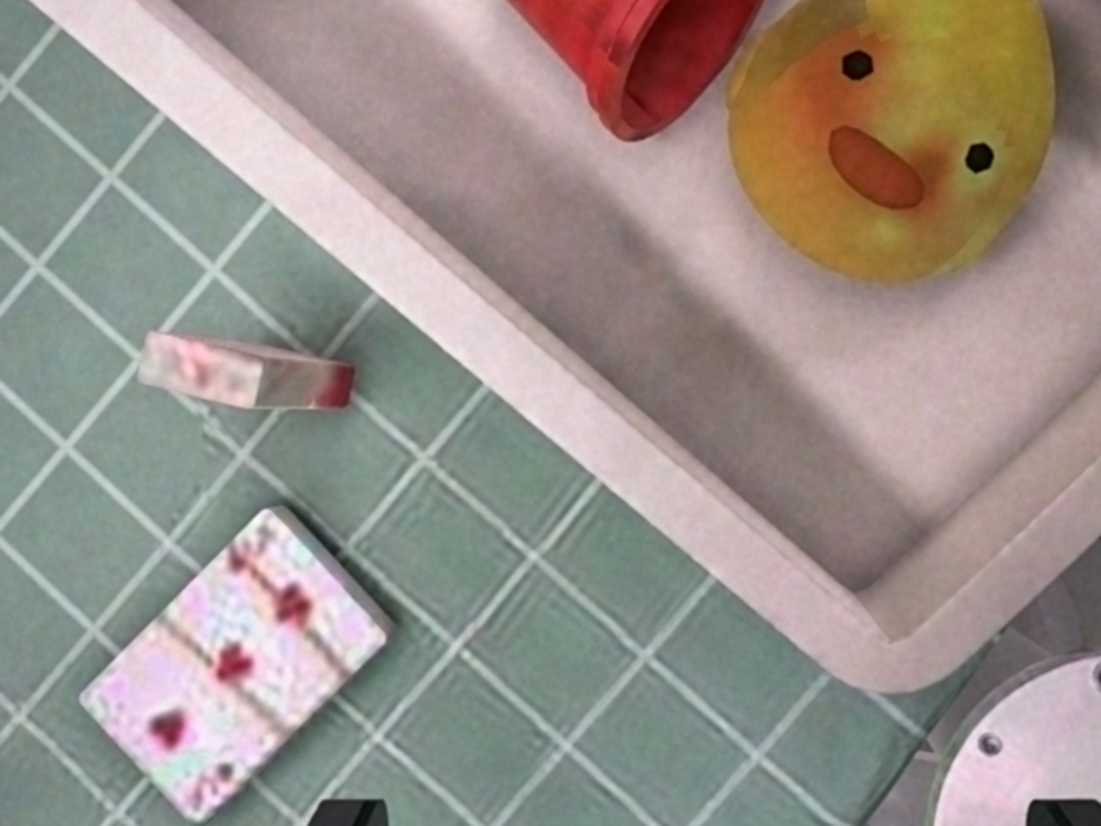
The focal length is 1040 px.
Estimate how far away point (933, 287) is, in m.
0.138
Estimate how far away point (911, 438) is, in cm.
13.8
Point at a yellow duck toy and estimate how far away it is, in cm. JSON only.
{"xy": [946, 87], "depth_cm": 10.3}
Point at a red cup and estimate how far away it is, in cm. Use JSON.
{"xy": [656, 10], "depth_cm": 11.3}
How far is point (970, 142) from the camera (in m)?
0.105
